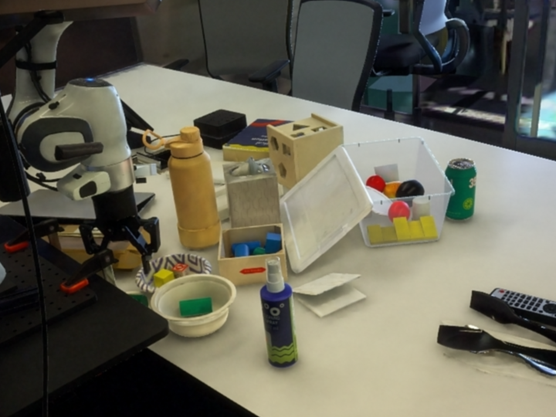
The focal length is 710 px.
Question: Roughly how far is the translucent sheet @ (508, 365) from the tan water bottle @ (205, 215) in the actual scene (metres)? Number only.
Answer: 0.69

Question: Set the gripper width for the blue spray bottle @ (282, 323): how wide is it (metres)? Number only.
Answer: 0.05

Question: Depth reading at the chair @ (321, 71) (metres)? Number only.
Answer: 2.55

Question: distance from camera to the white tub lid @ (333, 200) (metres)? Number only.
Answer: 1.48

